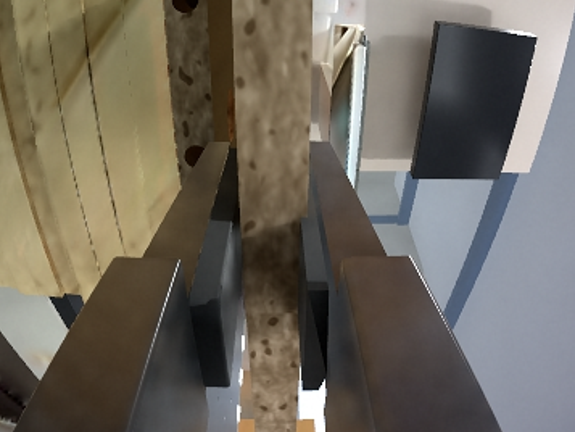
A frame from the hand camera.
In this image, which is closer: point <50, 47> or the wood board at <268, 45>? Pretty sure it's the wood board at <268, 45>.
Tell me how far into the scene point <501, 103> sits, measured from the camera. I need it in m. The depth is 1.122 metres.
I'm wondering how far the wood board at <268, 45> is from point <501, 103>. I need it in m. Close to 1.297 metres.
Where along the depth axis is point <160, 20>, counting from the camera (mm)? That's 71 millimetres.
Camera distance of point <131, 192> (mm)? Close to 90 millimetres.
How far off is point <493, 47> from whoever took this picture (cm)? Roughly 101.1 centimetres from the viewpoint.
